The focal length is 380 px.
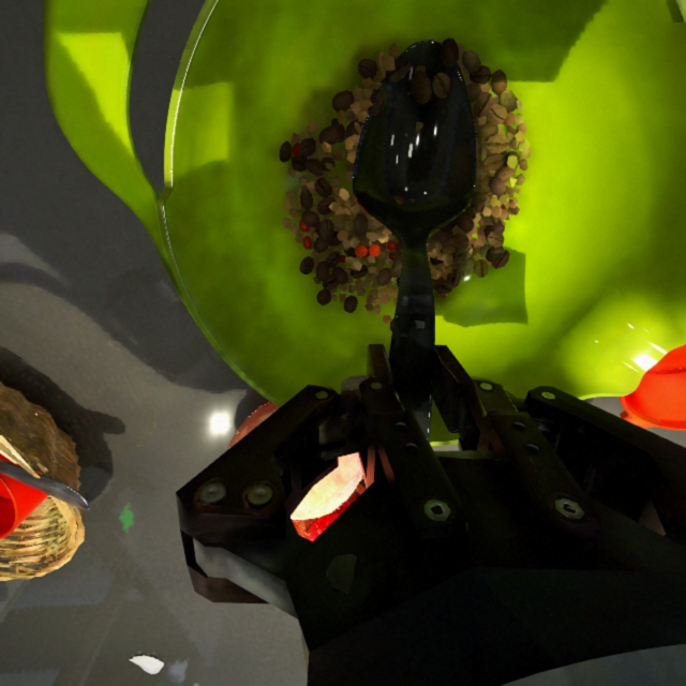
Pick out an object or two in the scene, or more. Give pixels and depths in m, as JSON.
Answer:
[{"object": "dark spoon", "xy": [448, 146], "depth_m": 0.178}]

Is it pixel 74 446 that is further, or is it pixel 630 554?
pixel 74 446

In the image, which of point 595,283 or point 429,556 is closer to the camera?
point 429,556

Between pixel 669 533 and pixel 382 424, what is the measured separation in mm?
67

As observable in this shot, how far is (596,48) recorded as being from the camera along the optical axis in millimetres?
141

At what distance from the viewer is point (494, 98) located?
171 millimetres

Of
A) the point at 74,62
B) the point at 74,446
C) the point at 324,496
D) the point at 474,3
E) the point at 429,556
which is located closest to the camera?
the point at 429,556

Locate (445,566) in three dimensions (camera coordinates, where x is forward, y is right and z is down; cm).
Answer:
(6.8, 1.8, 4.0)

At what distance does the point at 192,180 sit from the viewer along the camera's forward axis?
0.453ft

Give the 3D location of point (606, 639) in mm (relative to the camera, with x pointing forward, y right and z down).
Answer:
(38, 26, 30)

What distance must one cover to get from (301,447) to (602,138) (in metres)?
0.175

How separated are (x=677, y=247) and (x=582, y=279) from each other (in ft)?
0.133

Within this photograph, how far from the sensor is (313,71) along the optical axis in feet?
0.520

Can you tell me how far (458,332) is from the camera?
21.2 centimetres

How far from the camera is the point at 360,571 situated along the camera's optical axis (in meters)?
0.070

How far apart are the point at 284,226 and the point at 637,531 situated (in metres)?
0.174

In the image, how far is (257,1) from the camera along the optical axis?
0.118 meters

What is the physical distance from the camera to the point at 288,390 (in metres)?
0.168
